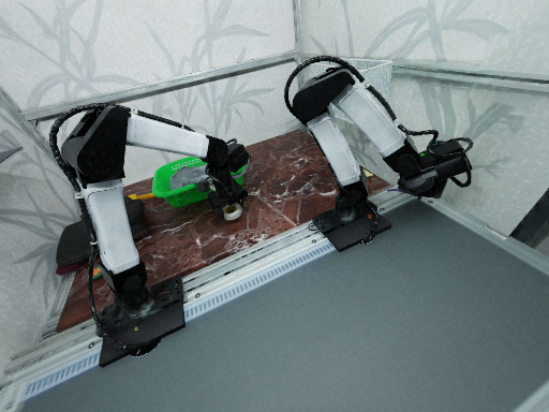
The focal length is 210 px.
Of point (384, 116) and the white wire mesh basket @ (365, 60), which is a longer way from the camera?
[1] the white wire mesh basket @ (365, 60)
[2] point (384, 116)
1
Measure the straight-line distance from the white wire mesh basket @ (365, 60) to the white tape roll @ (232, 216).
[1] 0.34 m
[2] 0.16 m
[3] 0.69 m
3
How far back from the lens is the white tape roll @ (232, 216)?
[1] 1.35 m
[2] 0.71 m
2
Which lies at the greater depth: the green plastic basket @ (159, 186) or point (82, 189)?
[1] point (82, 189)
[2] the green plastic basket @ (159, 186)
2
Can you tell me which is farther away, point (138, 121) or point (97, 291)?
[1] point (97, 291)
[2] point (138, 121)
1
